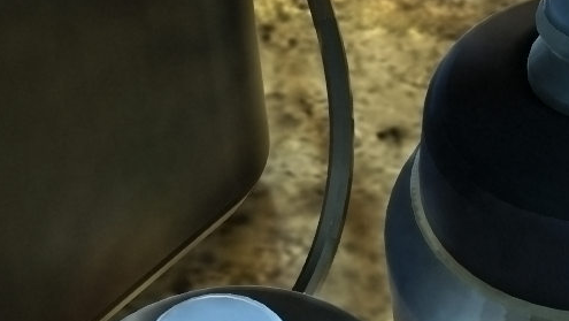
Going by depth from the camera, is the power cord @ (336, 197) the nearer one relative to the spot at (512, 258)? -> No.
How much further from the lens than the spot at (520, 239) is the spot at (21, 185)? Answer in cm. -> That's about 21.3 cm.
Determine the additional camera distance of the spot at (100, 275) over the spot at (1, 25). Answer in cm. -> Around 8.2 cm, I think.
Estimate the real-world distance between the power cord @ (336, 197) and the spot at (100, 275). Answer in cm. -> Best guess: 7.4 cm.
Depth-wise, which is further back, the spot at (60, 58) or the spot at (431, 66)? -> That would be the spot at (431, 66).
